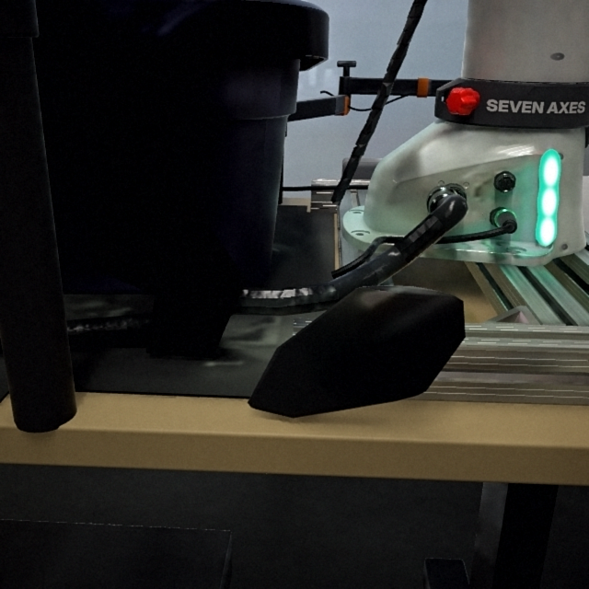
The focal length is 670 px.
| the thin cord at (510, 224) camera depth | 501 millimetres |
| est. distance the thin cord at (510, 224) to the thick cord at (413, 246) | 77 millimetres |
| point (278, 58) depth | 477 millimetres |
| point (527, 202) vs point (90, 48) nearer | point (90, 48) |
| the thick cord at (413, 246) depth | 491 millimetres |
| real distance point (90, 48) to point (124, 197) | 103 millimetres |
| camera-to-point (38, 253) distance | 342 millimetres |
